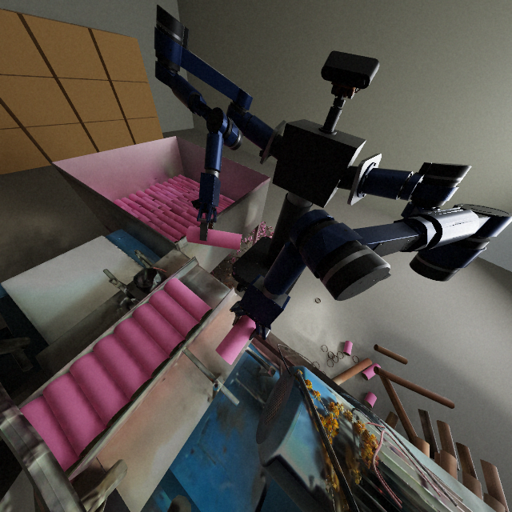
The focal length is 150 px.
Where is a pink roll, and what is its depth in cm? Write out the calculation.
Pixel: (235, 344)
Edges: (228, 332), (244, 344)
Size in pixels = √((244 − 228)² + (344 − 332)²) = 20 px
True size ≈ 5.0 cm
Distance = focal length × true size / size in pixels = 150 × 5.0 / 20 = 37.5 cm
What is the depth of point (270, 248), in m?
1.152
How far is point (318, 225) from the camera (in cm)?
18.4
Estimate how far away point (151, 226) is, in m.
1.013
